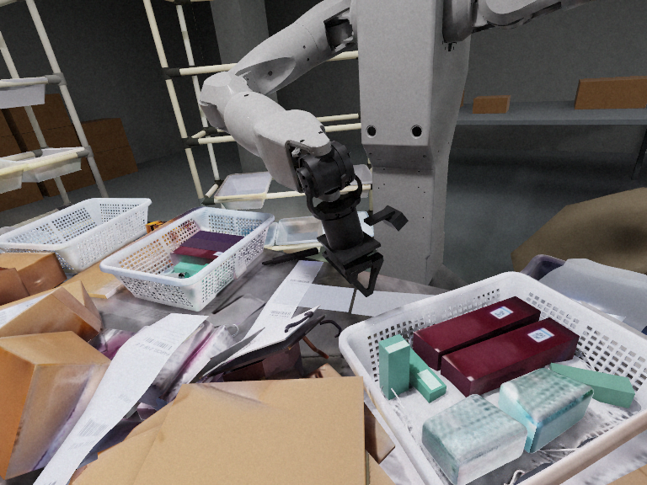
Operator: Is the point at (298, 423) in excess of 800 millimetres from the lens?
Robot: no
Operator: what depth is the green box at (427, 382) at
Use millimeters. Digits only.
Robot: 527
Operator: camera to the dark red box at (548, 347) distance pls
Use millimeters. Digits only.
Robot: 540
